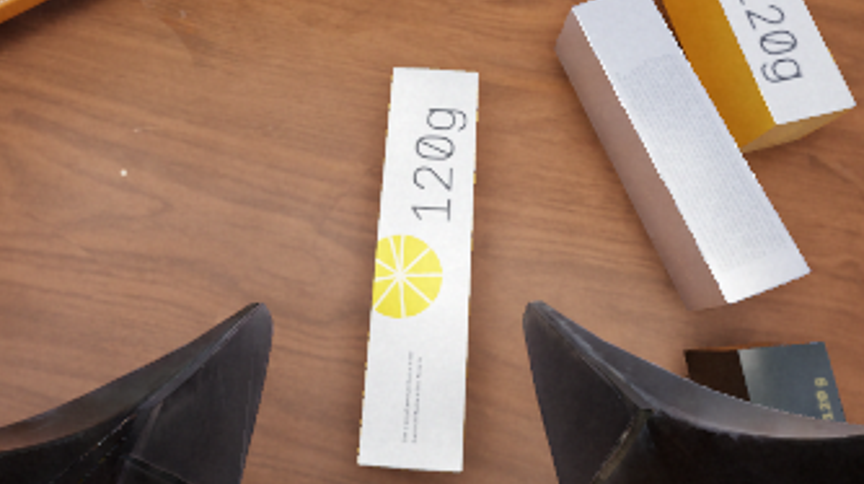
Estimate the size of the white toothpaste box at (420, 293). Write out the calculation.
Real span ≈ 18.4 cm
Edges: (409, 468), (436, 70)
Apparent span = √((436 − 409)² + (468 − 70)²) = 399 px
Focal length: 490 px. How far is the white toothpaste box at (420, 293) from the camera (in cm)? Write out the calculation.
Distance from the camera = focal length × real span ÷ apparent span = 490 × 18.4 ÷ 399 = 22.6 cm
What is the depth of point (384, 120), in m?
0.283
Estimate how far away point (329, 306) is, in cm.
25.7
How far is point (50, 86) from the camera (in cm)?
28.7
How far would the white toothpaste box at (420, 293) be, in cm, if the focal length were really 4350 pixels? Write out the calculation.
Distance from the camera = focal length × real span ÷ apparent span = 4350 × 18.4 ÷ 399 = 200.6 cm
